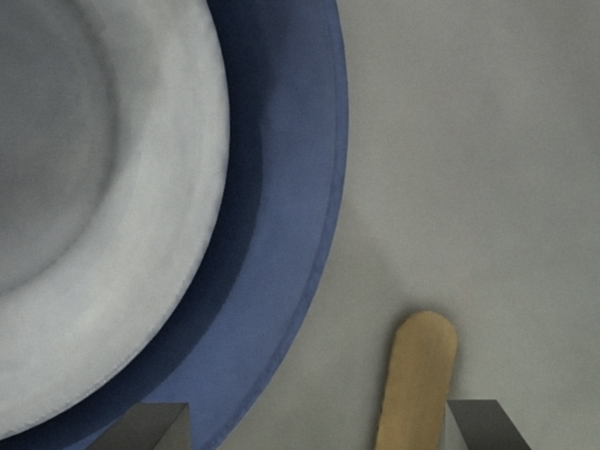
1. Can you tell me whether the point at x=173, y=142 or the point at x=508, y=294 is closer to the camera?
the point at x=173, y=142
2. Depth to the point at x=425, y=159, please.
approx. 0.228m
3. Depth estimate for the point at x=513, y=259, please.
approx. 0.235m
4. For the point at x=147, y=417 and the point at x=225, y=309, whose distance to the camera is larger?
the point at x=225, y=309
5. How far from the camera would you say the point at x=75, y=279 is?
approx. 0.204m
